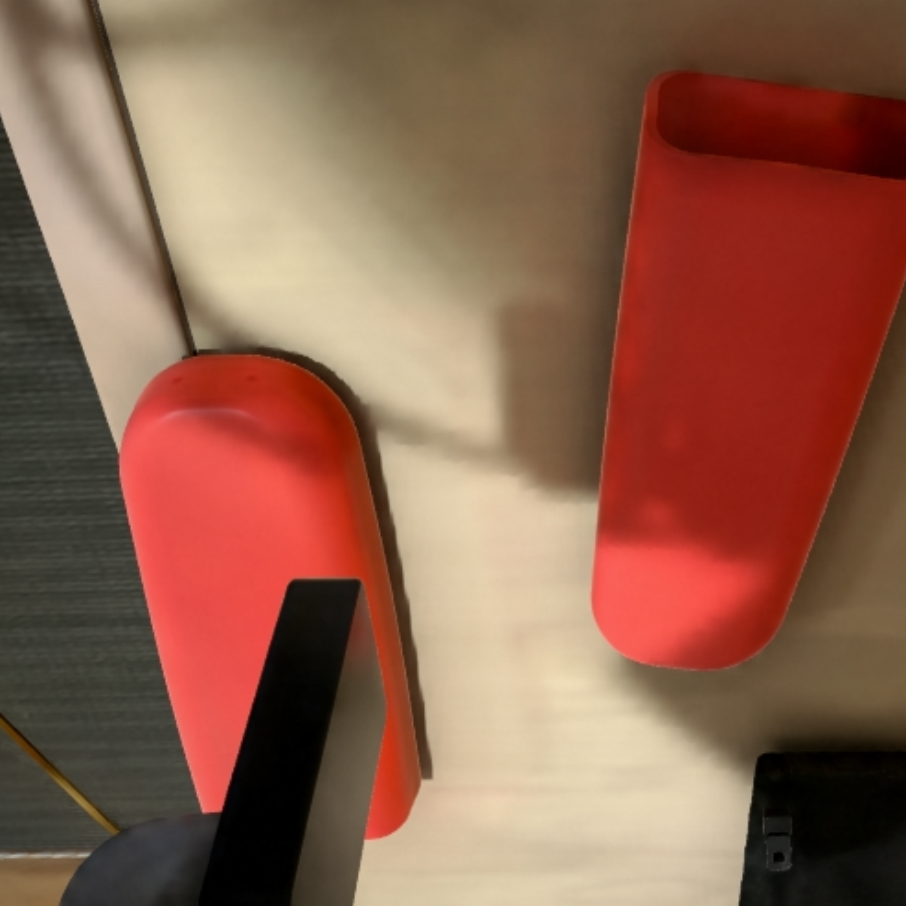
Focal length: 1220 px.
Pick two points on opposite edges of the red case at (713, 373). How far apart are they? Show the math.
Physical size ≈ 4.0 cm
Endpoints: (612, 360), (865, 394)
Size in pixels = sqrt((865 - 612)^2 + (394 - 360)^2) = 255 px
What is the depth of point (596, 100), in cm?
18.2
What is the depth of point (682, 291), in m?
0.180
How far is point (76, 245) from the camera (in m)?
0.197
